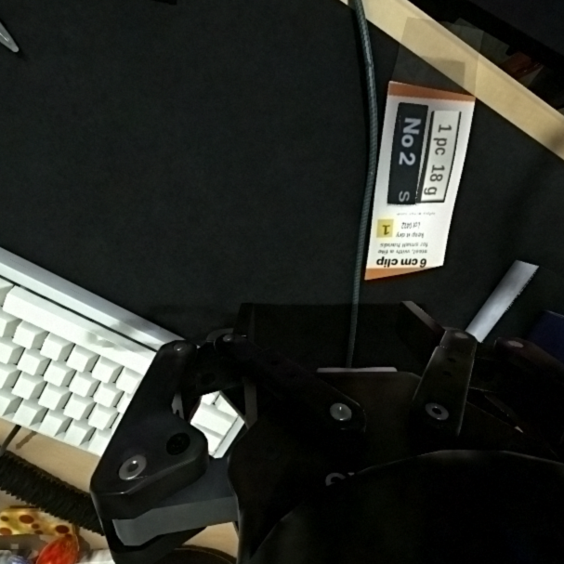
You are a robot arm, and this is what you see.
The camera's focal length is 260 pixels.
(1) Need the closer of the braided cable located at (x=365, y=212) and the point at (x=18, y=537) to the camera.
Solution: The braided cable located at (x=365, y=212)
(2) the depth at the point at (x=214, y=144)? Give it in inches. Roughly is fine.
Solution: 7 in
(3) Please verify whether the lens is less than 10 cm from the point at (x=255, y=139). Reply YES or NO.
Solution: NO
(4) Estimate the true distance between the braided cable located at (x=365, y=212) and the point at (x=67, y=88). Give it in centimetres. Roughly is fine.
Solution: 21 cm
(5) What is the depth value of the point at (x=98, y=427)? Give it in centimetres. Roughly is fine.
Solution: 21 cm
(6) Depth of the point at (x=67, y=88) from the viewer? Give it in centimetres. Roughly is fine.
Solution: 17 cm
